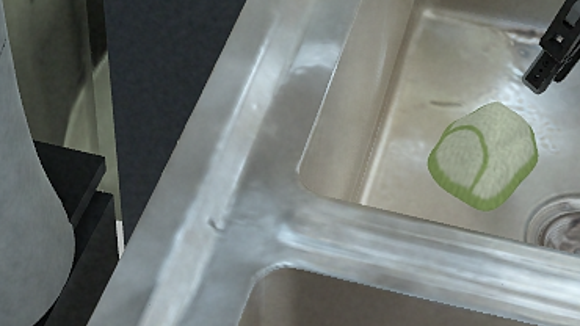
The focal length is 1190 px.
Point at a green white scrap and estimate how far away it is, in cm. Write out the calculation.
Position in the image: (491, 137)
Opposite edges: (449, 125), (519, 184)
Size in pixels = √((519 - 449)² + (184 - 125)²) = 92 px
Physical size ≈ 7.9 cm
Distance from the camera = focal length × physical size / size in pixels = 1190 × 7.9 / 92 = 102.2 cm
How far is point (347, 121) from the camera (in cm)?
83.1
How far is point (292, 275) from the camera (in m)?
0.62
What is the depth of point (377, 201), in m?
0.97
